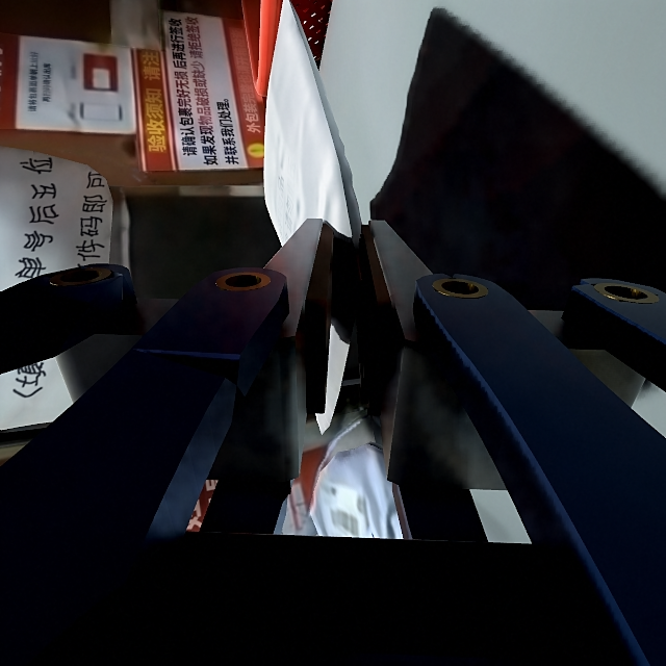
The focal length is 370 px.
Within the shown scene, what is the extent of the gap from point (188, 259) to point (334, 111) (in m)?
0.217

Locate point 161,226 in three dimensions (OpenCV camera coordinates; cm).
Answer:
(-14.5, -9.0, 31.2)

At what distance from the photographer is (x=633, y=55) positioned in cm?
11.0

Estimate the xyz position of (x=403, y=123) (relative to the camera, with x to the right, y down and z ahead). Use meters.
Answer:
(0.047, -0.139, 0.246)

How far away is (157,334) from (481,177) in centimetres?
18.7

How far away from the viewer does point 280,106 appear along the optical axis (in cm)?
16.8

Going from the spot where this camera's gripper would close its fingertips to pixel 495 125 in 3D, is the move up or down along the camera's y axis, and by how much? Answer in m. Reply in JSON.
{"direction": "up", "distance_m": 0.074}

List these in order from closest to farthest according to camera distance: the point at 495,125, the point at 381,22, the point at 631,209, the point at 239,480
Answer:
the point at 239,480
the point at 631,209
the point at 495,125
the point at 381,22

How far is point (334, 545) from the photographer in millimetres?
20

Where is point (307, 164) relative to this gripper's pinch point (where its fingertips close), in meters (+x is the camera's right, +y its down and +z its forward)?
(-0.011, -0.035, 0.019)

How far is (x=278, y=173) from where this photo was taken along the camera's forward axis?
0.174 metres

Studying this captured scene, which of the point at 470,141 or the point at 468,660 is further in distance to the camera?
the point at 470,141

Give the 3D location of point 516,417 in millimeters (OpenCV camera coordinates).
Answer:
(11, 5, 22)

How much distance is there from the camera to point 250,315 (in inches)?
1.33

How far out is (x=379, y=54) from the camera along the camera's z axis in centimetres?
26.9

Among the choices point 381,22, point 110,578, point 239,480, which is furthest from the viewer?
point 381,22

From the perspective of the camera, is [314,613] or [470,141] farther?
[470,141]

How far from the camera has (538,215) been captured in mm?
149

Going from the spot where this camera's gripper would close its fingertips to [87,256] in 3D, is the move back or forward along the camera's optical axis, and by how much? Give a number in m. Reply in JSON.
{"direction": "forward", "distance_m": 0.161}

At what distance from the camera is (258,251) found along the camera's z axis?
0.325 metres

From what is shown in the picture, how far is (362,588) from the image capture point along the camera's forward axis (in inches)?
0.71

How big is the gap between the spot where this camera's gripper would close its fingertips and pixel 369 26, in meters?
0.279

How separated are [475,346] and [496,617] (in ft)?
0.059

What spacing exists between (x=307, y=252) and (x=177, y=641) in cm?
6.0

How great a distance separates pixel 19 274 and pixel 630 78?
33.1cm

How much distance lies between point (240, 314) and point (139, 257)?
0.310 m

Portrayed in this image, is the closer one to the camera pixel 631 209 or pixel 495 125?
pixel 631 209
